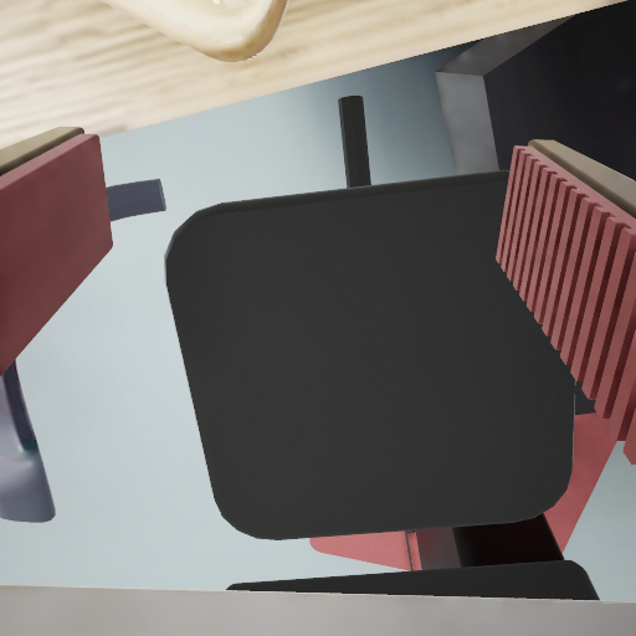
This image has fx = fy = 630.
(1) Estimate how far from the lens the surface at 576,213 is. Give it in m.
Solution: Depth: 0.083 meters.
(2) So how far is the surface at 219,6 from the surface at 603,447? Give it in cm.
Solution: That's roughly 109.4 centimeters.
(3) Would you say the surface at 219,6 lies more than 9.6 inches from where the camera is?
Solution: Nope
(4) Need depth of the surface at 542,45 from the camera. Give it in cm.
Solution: Roughly 59.5 centimeters from the viewpoint.
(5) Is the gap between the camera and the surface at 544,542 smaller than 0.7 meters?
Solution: Nope
